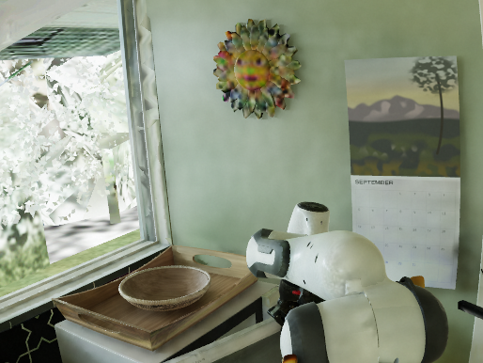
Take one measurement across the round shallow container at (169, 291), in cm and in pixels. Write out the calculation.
True span ≈ 23.9 cm
Opposite edges: (119, 292), (210, 284)
Span in pixels = sqrt((210 - 119)^2 + (292 - 284)^2) = 91 px
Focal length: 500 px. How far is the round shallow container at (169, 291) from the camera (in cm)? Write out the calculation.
Distance from the camera = focal length * true span / span in pixels = 500 * 23.9 / 91 = 131.3 cm
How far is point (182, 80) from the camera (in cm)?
159.0
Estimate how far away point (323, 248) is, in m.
0.659
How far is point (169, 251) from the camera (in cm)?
160.4
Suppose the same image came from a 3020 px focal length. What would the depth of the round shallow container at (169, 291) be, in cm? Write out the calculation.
Distance from the camera = focal length * true span / span in pixels = 3020 * 23.9 / 91 = 793.2 cm
